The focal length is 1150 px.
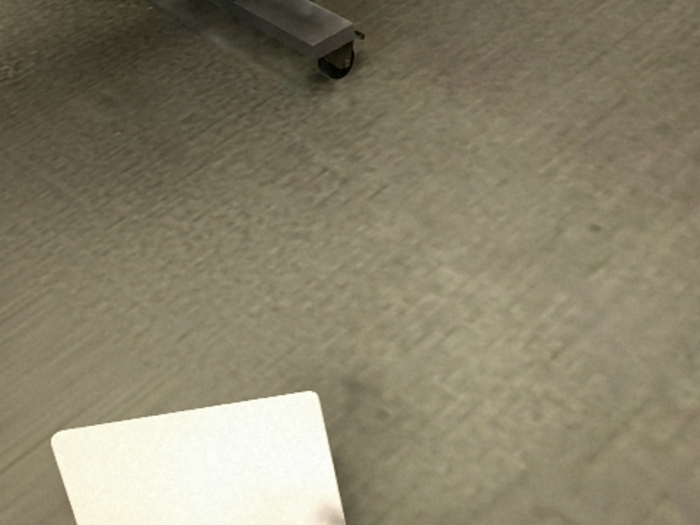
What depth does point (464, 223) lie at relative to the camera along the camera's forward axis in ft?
4.152

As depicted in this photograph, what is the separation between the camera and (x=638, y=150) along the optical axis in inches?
52.15

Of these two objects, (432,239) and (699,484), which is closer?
(699,484)

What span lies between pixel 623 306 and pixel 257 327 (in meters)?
0.369

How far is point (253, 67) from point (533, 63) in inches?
14.86

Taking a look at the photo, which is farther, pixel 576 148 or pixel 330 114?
pixel 330 114

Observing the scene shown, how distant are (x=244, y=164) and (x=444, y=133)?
0.246 meters

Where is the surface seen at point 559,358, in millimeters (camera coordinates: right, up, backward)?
(200, -91, -1100)

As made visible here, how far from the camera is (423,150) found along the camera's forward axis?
1.376 metres

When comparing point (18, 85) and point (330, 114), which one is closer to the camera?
point (330, 114)

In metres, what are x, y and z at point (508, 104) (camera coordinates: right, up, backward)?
(0.196, 0.196, -1.427)

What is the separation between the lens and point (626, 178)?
1.290 m

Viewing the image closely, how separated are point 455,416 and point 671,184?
1.321ft

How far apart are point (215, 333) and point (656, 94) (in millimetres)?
623

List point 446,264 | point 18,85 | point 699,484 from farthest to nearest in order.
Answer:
point 18,85, point 446,264, point 699,484

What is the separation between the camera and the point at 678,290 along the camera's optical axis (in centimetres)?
114.8

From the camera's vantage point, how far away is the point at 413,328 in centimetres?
115.3

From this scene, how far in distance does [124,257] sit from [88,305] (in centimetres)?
8.1

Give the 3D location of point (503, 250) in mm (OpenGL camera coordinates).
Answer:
(164, 13, -1225)

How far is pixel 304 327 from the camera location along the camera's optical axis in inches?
46.22

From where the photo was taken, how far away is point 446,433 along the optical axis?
3.436ft

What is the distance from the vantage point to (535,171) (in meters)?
1.320

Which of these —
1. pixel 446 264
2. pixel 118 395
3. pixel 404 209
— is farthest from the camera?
pixel 404 209
